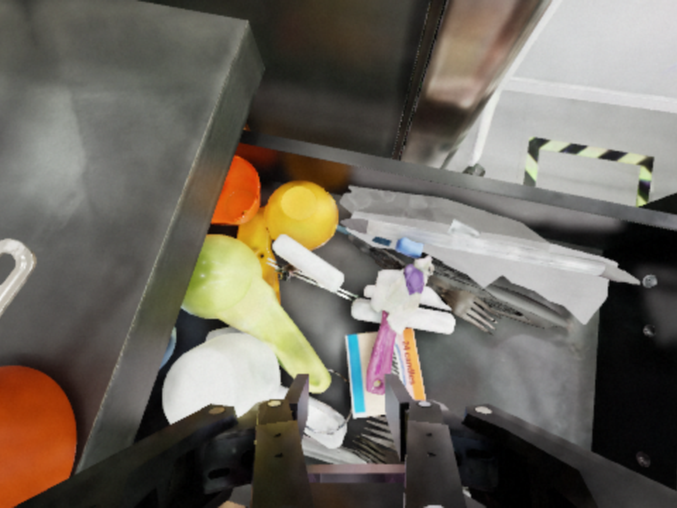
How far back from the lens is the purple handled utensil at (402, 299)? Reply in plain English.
The camera is 23.6 cm from the purple handled utensil at (402, 299).
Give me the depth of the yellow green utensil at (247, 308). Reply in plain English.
25.3 cm from the camera.
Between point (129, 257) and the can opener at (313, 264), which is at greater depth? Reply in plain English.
It's the can opener at (313, 264).
